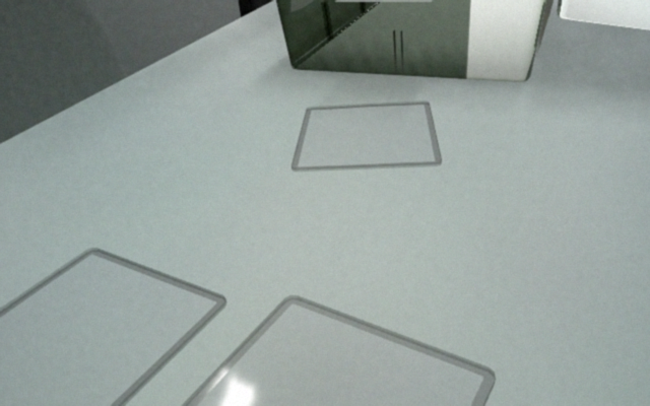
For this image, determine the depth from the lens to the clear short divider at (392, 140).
191 mm
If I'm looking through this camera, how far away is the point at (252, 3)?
1114 mm
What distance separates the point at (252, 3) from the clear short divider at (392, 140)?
1012 mm
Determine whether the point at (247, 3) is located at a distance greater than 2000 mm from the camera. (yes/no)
No
